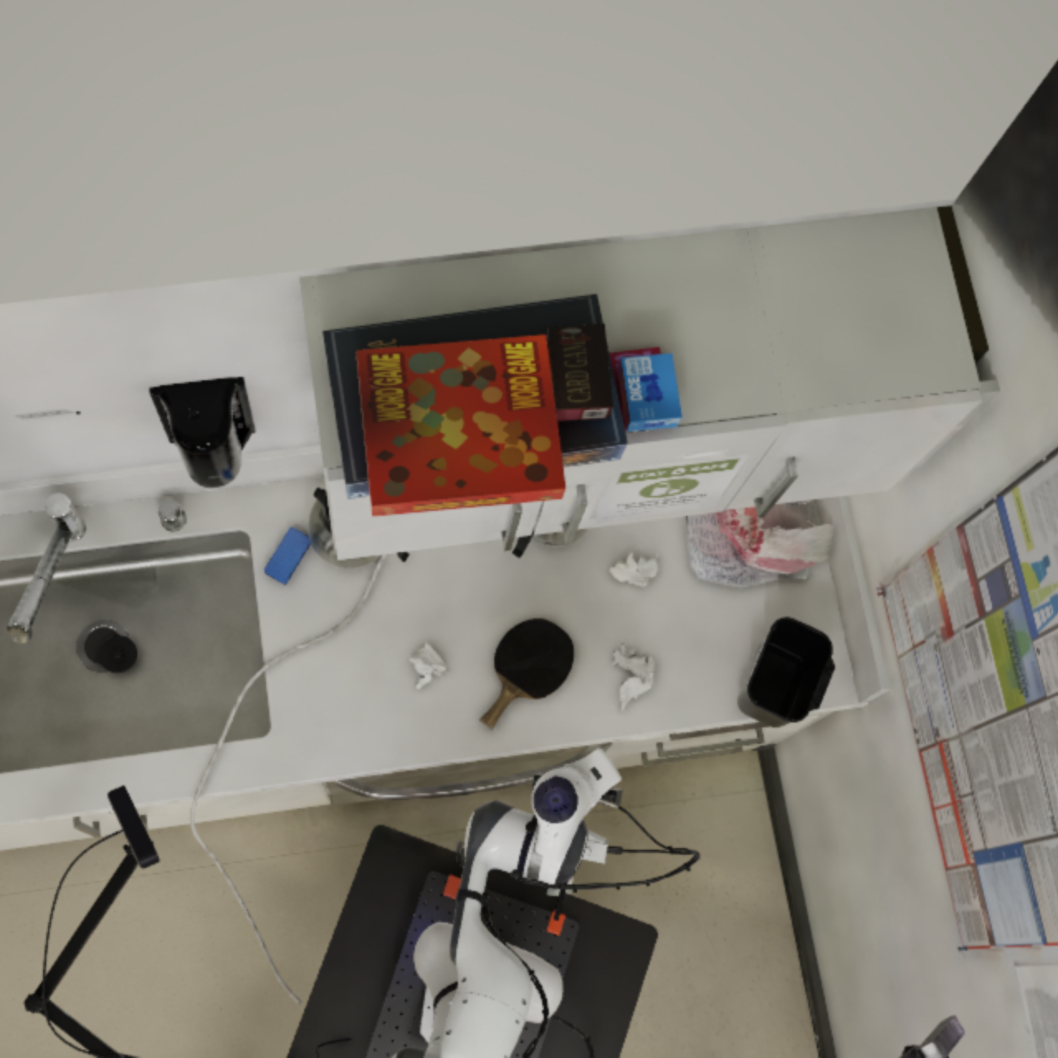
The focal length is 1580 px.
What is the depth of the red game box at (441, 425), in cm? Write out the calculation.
Actual span ≈ 26.9 cm
Opposite edges: (363, 433), (556, 415)
Span in the image = √((556 - 363)² + (433 - 415)²) = 194 px
Depth = focal length × actual span / span in the image = 1580 × 26.9 / 194 = 219.1 cm
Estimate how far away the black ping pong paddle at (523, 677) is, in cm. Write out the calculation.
Actual span ≈ 13.3 cm
Opposite edges: (495, 650), (543, 697)
Span in the image = √((543 - 495)² + (697 - 650)²) = 67 px
Depth = focal length × actual span / span in the image = 1580 × 13.3 / 67 = 313.6 cm
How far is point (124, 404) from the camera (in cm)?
275.9
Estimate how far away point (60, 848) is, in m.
3.87
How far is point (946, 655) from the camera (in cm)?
272.7
